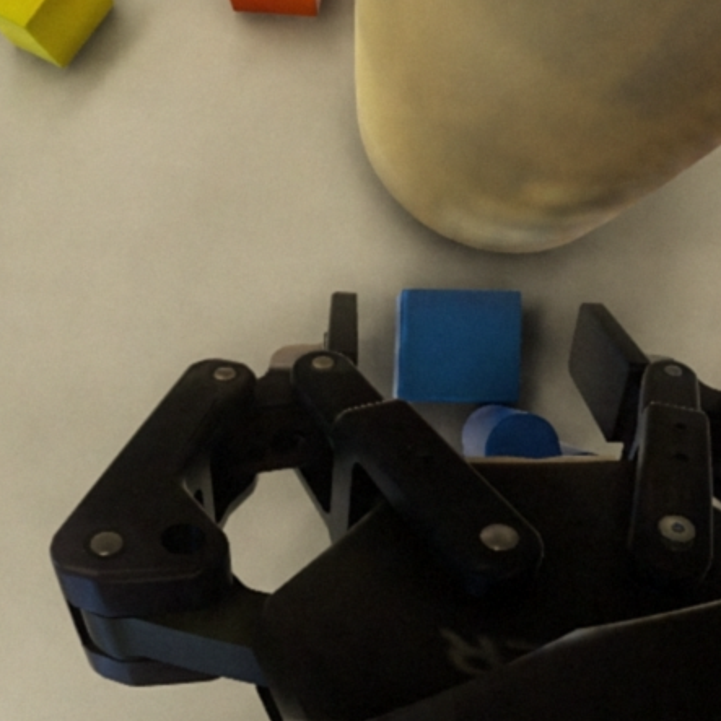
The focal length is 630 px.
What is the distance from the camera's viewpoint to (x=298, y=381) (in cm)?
11.9

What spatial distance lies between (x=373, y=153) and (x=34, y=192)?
0.11 m

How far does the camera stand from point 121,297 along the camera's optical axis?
0.599ft

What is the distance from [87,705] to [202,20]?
23.5 centimetres

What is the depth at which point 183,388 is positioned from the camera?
11.1 cm

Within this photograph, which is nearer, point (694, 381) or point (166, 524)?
point (166, 524)

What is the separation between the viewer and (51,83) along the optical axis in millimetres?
184

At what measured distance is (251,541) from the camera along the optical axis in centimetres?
18.2

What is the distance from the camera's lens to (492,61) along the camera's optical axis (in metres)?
0.08

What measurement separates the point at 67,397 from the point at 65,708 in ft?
0.36

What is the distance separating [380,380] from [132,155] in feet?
0.34

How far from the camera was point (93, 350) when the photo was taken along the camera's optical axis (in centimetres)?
18.2

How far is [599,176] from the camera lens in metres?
0.10

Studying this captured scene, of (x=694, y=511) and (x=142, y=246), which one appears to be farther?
(x=142, y=246)

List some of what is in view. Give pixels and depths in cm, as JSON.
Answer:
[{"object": "yellow block", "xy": [39, 4], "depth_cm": 15.2}, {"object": "blue block", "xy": [484, 360], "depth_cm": 16.5}]

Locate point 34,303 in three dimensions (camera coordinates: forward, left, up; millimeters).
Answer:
(183, 103, 15)

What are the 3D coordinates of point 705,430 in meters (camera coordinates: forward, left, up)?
(0.098, -0.059, -0.014)

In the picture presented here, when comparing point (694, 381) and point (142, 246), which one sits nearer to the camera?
point (694, 381)
